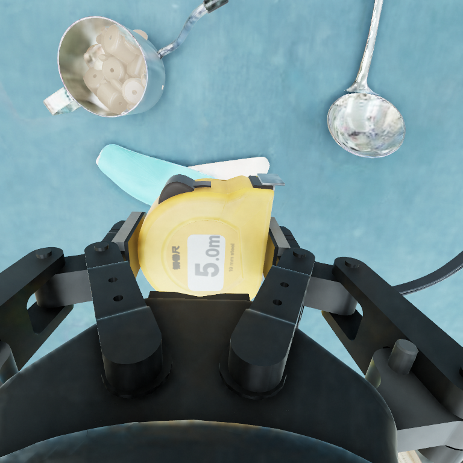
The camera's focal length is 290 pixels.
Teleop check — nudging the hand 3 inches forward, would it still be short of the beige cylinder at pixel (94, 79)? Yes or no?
Yes

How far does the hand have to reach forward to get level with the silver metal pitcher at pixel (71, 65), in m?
0.125 meters

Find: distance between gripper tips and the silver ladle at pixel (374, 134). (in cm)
23.7 centimeters

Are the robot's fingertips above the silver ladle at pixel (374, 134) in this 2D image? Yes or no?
No

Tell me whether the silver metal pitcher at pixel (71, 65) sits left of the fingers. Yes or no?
Yes

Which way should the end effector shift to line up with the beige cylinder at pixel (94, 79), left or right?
Left

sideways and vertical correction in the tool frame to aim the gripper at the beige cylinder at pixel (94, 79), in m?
Left by 0.094 meters, then up by 0.078 meters

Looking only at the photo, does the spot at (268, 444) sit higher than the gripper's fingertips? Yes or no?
No

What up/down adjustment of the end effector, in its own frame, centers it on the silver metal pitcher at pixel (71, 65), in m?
Up by 0.087 meters

